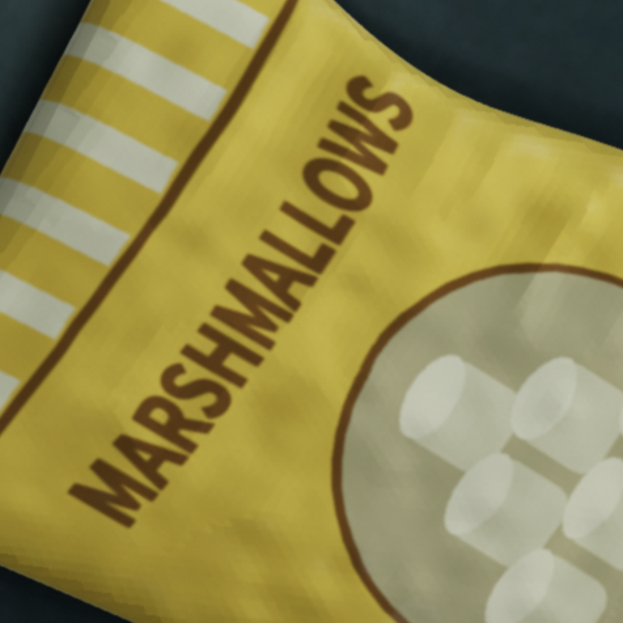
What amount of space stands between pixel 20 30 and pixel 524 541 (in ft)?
0.586

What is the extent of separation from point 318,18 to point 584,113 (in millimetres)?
76

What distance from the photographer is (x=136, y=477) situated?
0.456 m

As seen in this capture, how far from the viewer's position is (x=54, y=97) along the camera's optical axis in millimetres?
484

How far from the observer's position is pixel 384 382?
45.5 centimetres

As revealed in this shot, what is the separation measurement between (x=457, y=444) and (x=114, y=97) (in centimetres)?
11.5

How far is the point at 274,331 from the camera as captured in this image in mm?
457

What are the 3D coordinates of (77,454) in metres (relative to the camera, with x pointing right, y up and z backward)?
(-0.053, -0.033, -0.458)

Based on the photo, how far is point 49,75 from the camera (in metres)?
0.503

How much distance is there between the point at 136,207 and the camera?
1.532 ft

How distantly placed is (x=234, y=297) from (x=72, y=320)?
0.038m

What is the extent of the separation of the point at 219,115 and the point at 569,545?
0.127 m

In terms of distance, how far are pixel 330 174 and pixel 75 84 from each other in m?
0.067

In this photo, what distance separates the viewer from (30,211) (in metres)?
0.473

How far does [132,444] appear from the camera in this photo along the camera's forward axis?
45.6 cm

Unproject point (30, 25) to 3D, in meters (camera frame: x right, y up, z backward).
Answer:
(-0.070, 0.071, -0.505)

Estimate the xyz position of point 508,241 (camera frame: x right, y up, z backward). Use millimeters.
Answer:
(45, 16, -465)

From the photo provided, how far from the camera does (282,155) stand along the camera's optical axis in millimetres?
468
